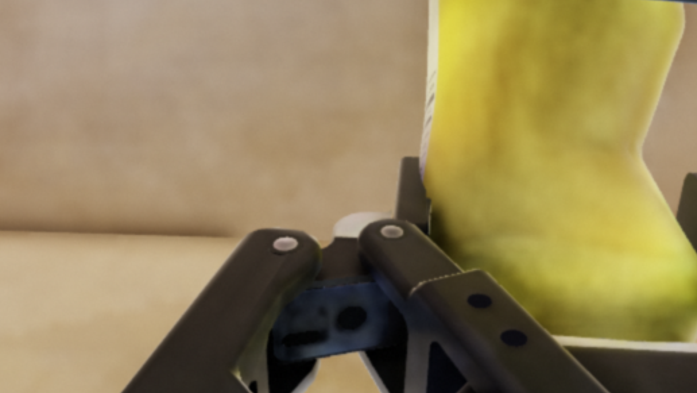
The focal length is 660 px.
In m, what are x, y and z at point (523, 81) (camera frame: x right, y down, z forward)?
(0.037, -0.024, 0.135)

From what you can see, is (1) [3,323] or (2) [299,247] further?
(1) [3,323]

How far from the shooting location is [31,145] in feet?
0.82

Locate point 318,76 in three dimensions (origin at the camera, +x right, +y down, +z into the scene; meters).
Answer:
(-0.010, -0.043, 0.234)

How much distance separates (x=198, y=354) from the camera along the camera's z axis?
0.09 m

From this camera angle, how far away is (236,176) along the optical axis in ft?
0.81

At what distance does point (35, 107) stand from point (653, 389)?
22.6 centimetres

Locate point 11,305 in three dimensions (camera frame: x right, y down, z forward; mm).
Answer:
(-97, 31, 208)

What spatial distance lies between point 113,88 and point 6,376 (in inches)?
4.11

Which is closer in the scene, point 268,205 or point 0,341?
point 0,341

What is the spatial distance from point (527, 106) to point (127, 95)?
0.16m

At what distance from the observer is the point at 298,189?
0.25 meters

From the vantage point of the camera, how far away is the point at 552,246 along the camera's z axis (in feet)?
0.38

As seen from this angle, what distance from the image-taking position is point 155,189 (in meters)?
0.25

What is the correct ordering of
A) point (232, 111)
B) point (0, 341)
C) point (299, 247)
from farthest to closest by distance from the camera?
point (232, 111)
point (0, 341)
point (299, 247)

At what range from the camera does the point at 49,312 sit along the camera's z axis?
0.20 metres

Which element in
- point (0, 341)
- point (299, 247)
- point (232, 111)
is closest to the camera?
point (299, 247)

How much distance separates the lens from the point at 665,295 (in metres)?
0.12

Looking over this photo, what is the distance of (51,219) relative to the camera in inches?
10.21

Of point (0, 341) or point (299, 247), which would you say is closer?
point (299, 247)

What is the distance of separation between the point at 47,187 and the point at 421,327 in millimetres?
198

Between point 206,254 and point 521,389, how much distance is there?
0.587ft

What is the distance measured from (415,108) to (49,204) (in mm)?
139
